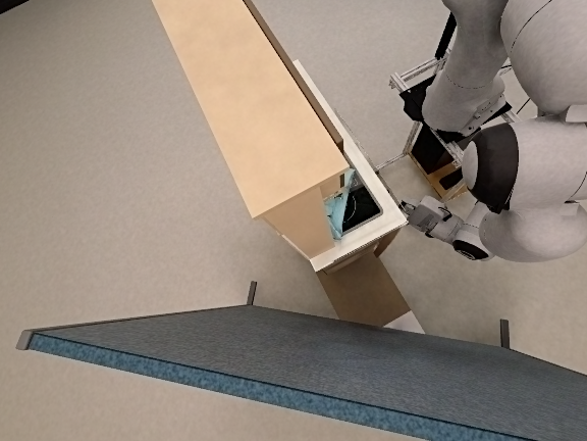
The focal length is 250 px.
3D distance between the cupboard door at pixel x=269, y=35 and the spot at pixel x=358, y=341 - 29.5 in
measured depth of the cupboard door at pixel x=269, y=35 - 12.3 in
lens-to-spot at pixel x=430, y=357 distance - 24.9 in
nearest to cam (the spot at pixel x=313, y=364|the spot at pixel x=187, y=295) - the spot at pixel x=313, y=364
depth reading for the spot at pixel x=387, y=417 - 12.1 in
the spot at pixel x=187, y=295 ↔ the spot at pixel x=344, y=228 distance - 44.1 in
